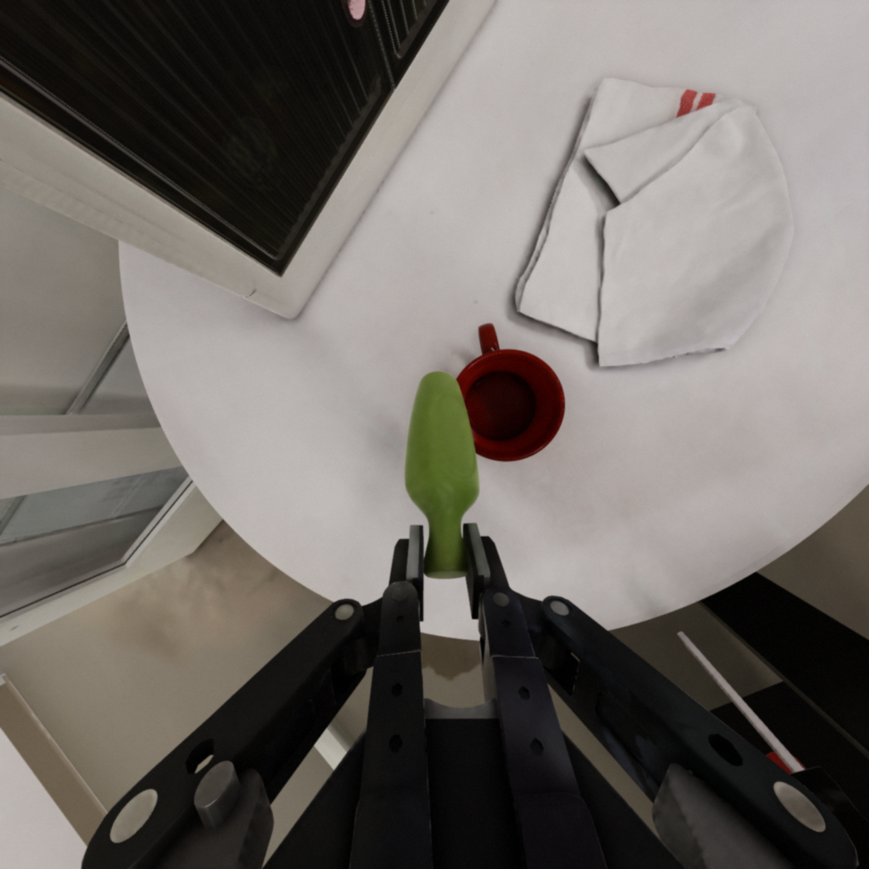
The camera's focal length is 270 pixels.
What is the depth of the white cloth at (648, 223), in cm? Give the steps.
True size ≈ 19.5 cm
Opposite edges: (556, 187), (779, 276)
Size in pixels = √((779 − 556)² + (276 − 187)²) = 240 px
Distance from the camera = focal length × true size ÷ size in pixels = 270 × 19.5 ÷ 240 = 21.9 cm
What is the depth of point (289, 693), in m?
0.066
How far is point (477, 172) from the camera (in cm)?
28.5
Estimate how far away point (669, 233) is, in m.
0.242
